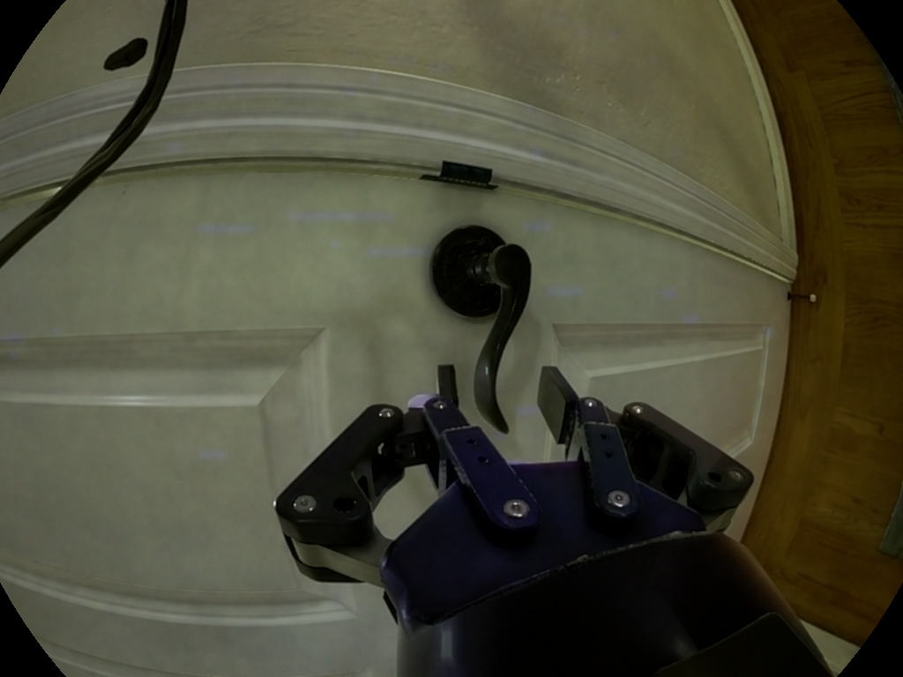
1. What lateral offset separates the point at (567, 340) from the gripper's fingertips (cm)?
right: 8.3 cm
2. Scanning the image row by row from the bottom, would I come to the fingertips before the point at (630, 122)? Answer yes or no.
yes
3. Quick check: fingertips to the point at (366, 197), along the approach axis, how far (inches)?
3.0 in
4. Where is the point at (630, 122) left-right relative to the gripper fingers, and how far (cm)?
right: 17.5 cm
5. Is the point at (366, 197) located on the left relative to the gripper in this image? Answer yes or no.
yes
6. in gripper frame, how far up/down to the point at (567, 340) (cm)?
down: 1.9 cm
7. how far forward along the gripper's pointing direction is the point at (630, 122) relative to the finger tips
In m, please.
0.189 m
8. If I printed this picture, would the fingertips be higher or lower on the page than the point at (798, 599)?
higher
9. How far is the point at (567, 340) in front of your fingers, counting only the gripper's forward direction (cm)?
12.2 cm
